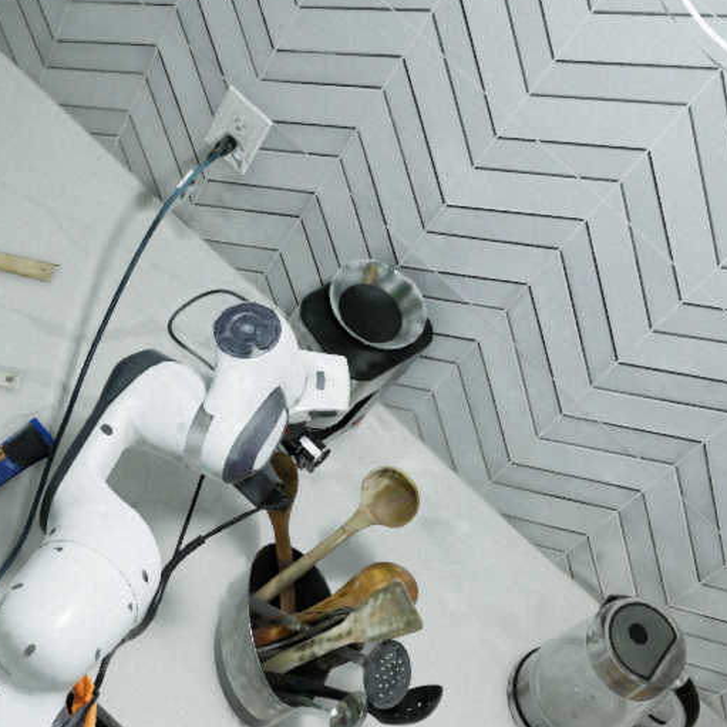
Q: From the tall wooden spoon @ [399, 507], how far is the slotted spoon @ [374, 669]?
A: 0.20 metres
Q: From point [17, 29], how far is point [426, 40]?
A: 0.74 metres
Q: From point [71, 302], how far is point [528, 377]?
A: 0.65 metres
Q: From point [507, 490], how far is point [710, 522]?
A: 0.33 metres
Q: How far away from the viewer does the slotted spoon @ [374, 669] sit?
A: 1.92 metres
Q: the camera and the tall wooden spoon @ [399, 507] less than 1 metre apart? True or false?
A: false
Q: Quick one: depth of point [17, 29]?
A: 2.37 metres
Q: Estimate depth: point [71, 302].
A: 2.27 metres
